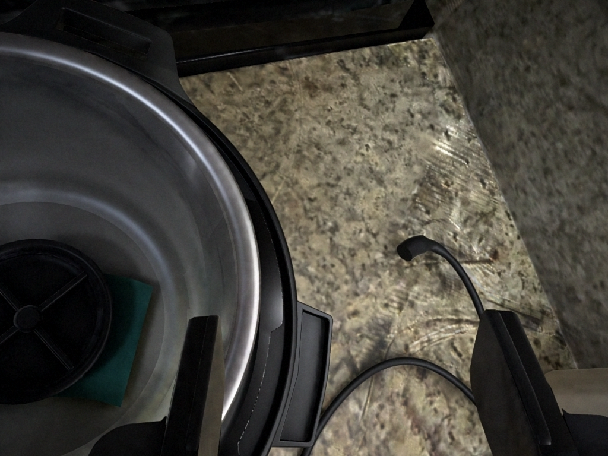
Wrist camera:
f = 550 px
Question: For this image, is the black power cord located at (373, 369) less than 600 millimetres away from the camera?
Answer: yes

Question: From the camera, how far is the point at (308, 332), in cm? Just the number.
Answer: 24.9

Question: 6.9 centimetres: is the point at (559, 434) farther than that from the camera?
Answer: yes

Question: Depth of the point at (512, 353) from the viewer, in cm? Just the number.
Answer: 10.7

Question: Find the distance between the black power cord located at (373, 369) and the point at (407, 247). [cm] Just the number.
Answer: 10.4

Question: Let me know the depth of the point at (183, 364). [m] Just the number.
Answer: 0.106

